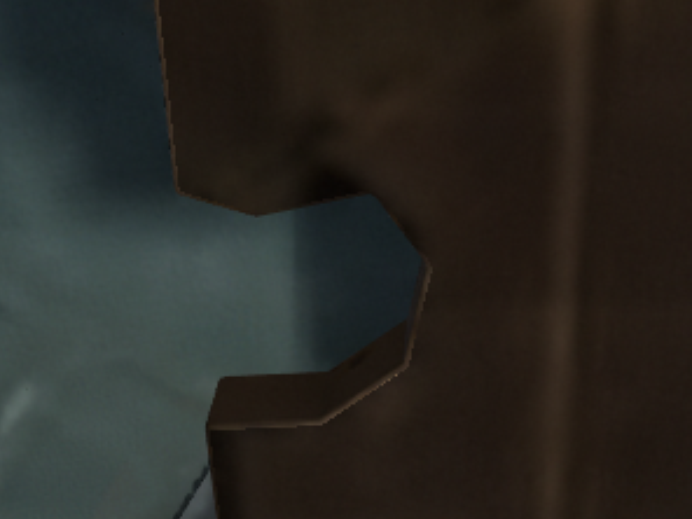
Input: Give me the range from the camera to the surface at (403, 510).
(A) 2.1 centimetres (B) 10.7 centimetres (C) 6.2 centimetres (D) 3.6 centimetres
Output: (B)
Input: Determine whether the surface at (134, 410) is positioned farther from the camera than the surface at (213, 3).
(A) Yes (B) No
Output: (A)
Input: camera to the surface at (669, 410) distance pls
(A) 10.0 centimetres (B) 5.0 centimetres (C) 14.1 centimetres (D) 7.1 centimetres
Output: (A)
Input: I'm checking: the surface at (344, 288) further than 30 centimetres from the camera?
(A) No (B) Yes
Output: (A)
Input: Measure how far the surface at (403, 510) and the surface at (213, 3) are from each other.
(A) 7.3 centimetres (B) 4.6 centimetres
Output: (B)
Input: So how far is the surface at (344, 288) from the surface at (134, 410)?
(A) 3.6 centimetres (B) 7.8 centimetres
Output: (A)
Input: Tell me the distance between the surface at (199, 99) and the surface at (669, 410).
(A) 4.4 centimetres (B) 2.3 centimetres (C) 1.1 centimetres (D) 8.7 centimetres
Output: (A)
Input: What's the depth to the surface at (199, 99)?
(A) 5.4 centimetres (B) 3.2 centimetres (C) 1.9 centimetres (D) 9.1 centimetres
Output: (D)
